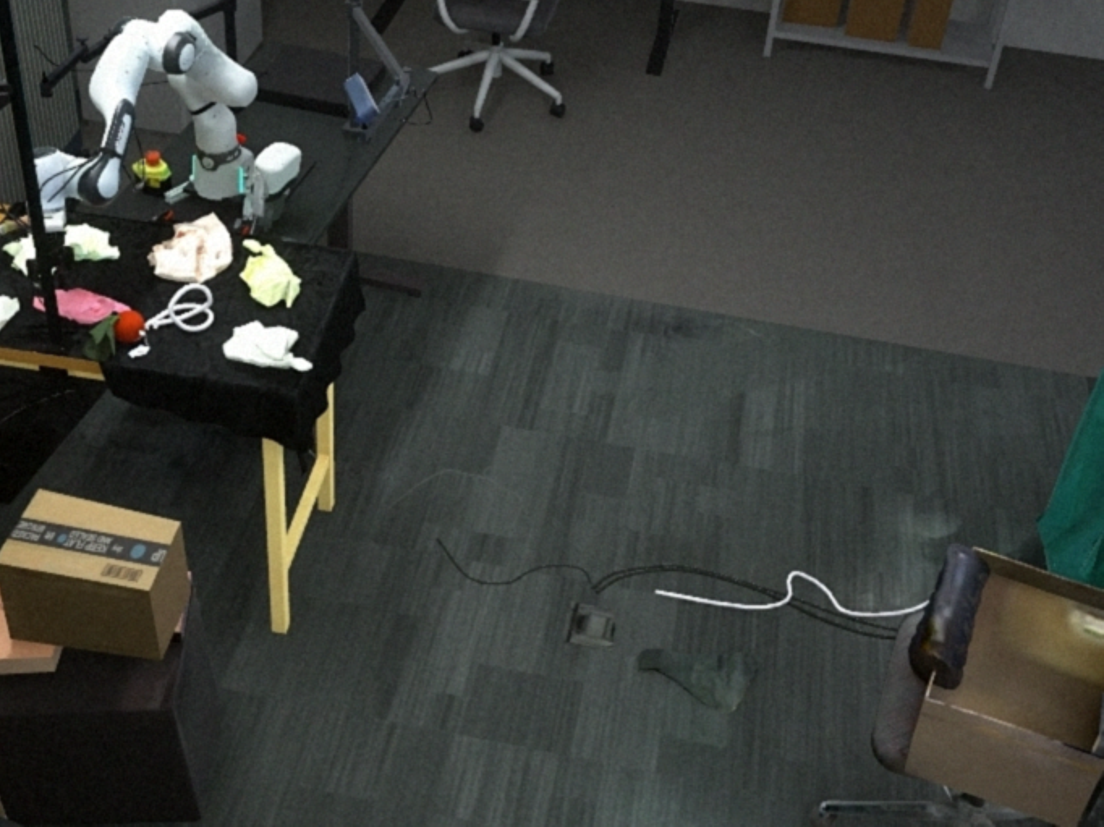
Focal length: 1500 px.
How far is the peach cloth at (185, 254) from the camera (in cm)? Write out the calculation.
Physical size ≈ 20.5 cm
Edges: (153, 265), (229, 240)
Size in the image = sqrt((229 - 153)^2 + (265 - 240)^2) = 80 px
Distance = focal length * physical size / size in the image = 1500 * 20.5 / 80 = 384.4 cm
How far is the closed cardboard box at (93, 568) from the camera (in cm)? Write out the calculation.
Physical size ≈ 31.9 cm
Edges: (75, 648), (109, 505)
Size in the image = sqrt((109 - 75)^2 + (648 - 505)^2) = 147 px
Distance = focal length * physical size / size in the image = 1500 * 31.9 / 147 = 325.5 cm
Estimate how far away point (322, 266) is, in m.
3.883
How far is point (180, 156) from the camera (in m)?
4.439
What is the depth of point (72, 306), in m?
3.668
